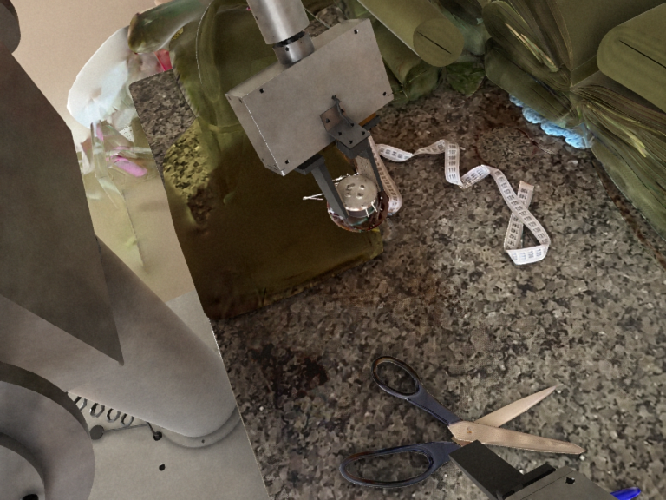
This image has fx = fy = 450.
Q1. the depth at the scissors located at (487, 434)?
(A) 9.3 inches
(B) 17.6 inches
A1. (B)

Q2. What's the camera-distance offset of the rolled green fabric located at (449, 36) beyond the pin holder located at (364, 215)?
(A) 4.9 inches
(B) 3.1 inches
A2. (A)

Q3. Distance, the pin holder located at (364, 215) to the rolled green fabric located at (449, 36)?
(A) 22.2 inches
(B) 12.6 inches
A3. (B)

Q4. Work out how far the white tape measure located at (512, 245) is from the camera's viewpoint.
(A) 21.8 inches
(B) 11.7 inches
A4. (A)

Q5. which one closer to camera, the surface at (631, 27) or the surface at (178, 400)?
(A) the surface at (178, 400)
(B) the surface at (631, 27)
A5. (B)

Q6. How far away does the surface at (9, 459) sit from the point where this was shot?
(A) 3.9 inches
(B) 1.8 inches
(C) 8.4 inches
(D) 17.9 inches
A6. (C)

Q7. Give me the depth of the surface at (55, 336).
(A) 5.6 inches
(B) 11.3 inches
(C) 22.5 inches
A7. (B)

